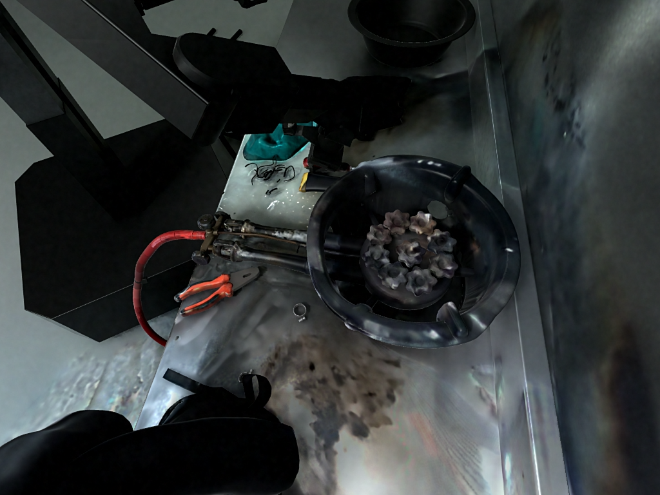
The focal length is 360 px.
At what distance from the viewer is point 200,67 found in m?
0.41

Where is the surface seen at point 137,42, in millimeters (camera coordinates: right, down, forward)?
(-214, -228, 403)

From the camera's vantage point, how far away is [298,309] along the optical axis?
27.03 inches

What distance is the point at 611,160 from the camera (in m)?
0.43

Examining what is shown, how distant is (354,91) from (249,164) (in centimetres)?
37.0

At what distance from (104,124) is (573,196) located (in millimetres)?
1832

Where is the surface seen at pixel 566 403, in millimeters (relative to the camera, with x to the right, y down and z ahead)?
(303, 200, 464)

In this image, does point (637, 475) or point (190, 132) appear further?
point (190, 132)

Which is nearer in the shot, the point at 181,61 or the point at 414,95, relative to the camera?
the point at 181,61

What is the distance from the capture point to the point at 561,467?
448mm

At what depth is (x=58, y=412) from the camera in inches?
40.27

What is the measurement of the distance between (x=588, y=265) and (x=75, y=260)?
1.16 meters

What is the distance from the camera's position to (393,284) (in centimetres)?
57.2

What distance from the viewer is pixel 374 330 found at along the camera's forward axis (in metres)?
0.50

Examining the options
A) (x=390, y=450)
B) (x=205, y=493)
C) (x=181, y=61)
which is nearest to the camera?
(x=205, y=493)

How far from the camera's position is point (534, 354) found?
1.700ft

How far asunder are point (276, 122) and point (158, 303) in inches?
29.96
